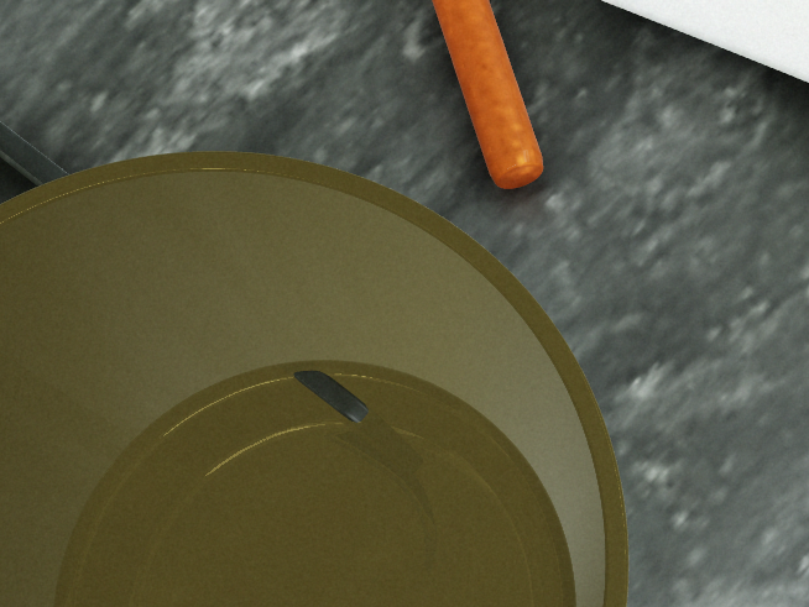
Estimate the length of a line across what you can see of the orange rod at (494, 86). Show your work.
True size ≈ 1.2 cm
Edge pixels: (464, 97), (515, 80)
Size in pixels = √((515 - 464)² + (97 - 80)²) = 54 px
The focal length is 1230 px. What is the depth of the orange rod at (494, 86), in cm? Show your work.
Distance from the camera = focal length · true size / size in pixels = 1230 · 1.2 / 54 = 27.3 cm
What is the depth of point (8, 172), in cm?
25.9
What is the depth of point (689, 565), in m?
0.255
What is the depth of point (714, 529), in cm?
25.6
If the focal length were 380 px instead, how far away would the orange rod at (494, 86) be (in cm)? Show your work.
Distance from the camera = focal length · true size / size in pixels = 380 · 1.2 / 54 = 8.4 cm
